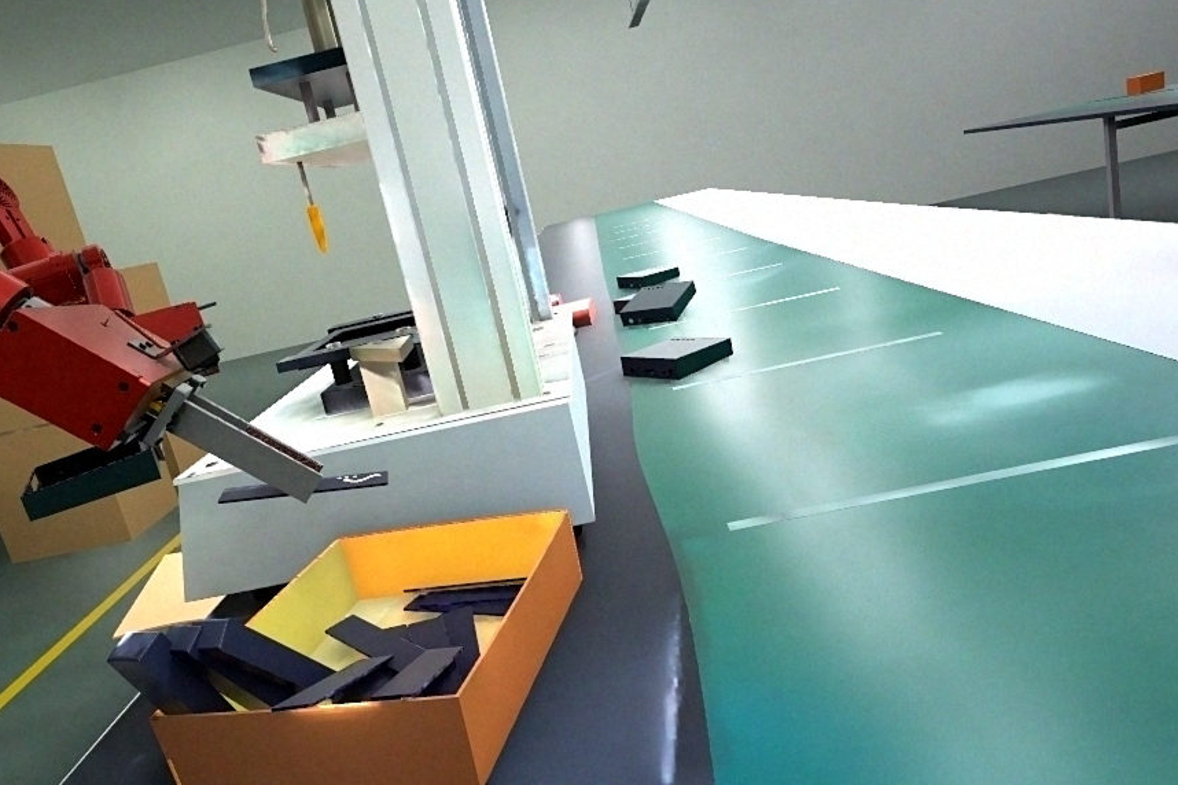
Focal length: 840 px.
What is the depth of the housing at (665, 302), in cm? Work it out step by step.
Actual span ≈ 12.4 cm
Opposite edges: (622, 308), (690, 299)
Apparent span = √((690 - 622)² + (308 - 299)²) = 69 px
Distance = focal length · actual span / apparent span = 840 · 12.4 / 69 = 151.0 cm
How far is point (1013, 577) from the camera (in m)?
0.48
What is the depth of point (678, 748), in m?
0.41
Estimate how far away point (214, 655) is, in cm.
42.9
